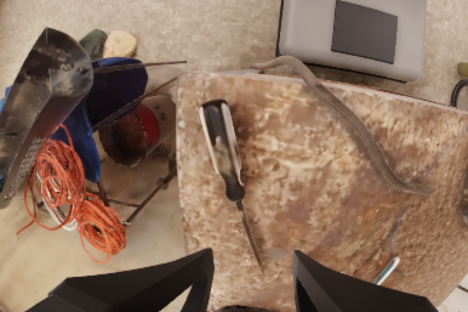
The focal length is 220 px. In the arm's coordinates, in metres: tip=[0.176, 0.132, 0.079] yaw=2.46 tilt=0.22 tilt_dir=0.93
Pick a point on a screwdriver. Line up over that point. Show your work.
Screwdriver: at (220, 120)
Where the gripper would land: (257, 196)
Offset right in the picture ≈ -0.019 m
Offset up in the picture ≈ 0.060 m
Picture right, in the arm's axes = (cos(yaw), sin(yaw)) = (cos(2.46), sin(2.46)) = (-0.777, 0.630)
Picture up, in the arm's axes = (-sin(yaw), cos(yaw)) = (-0.630, -0.777)
Move = offset right × picture right + offset up × picture up = -0.019 × (-0.777, 0.630) + 0.060 × (-0.630, -0.777) = (-0.023, -0.059) m
New position = tip + move = (0.176, 0.132) + (-0.023, -0.059) = (0.153, 0.073) m
Distance to move = √((-0.023)² + (-0.059)²) = 0.063 m
Lined up before the move (within 0.02 m)? 0.063 ≥ 0.02, so no
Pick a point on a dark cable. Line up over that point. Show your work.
Dark cable: at (378, 157)
Where the gripper would land: (257, 196)
Offset right in the picture ≈ 0.084 m
Offset up in the picture ≈ 0.032 m
Picture right, in the arm's axes = (cos(yaw), sin(yaw)) = (cos(2.46), sin(2.46)) = (-0.777, 0.630)
Picture up, in the arm's axes = (-sin(yaw), cos(yaw)) = (-0.630, -0.777)
Move = offset right × picture right + offset up × picture up = 0.084 × (-0.777, 0.630) + 0.032 × (-0.630, -0.777) = (-0.085, 0.028) m
New position = tip + move = (0.176, 0.132) + (-0.085, 0.028) = (0.091, 0.160) m
Distance to move = √((-0.085)² + 0.028²) = 0.089 m
Lined up before the move (within 0.02 m)? 0.089 ≥ 0.02, so no
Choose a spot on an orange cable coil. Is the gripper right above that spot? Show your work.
Orange cable coil: at (92, 209)
Where the gripper would land: (257, 196)
Offset right in the picture ≈ -0.308 m
Offset up in the picture ≈ -0.134 m
Picture right, in the arm's axes = (cos(yaw), sin(yaw)) = (cos(2.46), sin(2.46)) = (-0.777, 0.630)
Picture up, in the arm's axes = (-sin(yaw), cos(yaw)) = (-0.630, -0.777)
Move = offset right × picture right + offset up × picture up = -0.308 × (-0.777, 0.630) + (-0.134) × (-0.630, -0.777) = (0.324, -0.090) m
New position = tip + move = (0.176, 0.132) + (0.324, -0.090) = (0.500, 0.042) m
Distance to move = √(0.324² + (-0.090)²) = 0.336 m
Lined up (within 0.02 m)? 0.336 ≥ 0.02, so no
